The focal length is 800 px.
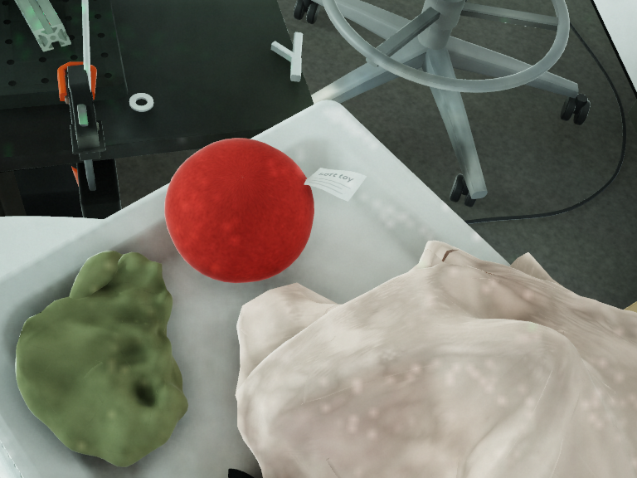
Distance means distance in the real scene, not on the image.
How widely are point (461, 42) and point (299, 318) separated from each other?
1414 mm

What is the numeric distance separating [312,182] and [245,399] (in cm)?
11.5

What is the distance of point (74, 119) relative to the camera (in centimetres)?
61.3

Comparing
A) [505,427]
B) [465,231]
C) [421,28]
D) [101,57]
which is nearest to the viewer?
[505,427]

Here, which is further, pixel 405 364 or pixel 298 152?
pixel 298 152

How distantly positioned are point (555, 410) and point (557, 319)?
0.256 ft

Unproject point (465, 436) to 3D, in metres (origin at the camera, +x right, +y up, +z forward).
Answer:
(0.059, -0.079, 0.320)

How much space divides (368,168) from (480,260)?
0.11m

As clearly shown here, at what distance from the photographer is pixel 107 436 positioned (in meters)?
0.34

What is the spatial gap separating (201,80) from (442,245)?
407 mm

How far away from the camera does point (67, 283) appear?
398 mm

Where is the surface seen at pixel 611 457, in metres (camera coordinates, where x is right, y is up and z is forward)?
(0.114, -0.085, 0.309)

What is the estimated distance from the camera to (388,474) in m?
0.33

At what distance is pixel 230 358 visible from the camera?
39.7 centimetres

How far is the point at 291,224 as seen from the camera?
1.255 feet

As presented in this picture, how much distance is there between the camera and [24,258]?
1.930 ft

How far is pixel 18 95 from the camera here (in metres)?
0.66

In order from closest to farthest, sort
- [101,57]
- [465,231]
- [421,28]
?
1. [465,231]
2. [101,57]
3. [421,28]

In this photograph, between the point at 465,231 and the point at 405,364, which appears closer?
the point at 405,364

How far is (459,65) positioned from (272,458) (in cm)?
144.2

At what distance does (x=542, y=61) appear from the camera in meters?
1.48

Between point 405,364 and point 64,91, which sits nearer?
point 405,364

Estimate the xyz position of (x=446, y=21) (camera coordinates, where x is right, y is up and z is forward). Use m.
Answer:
(0.252, 0.426, 1.568)
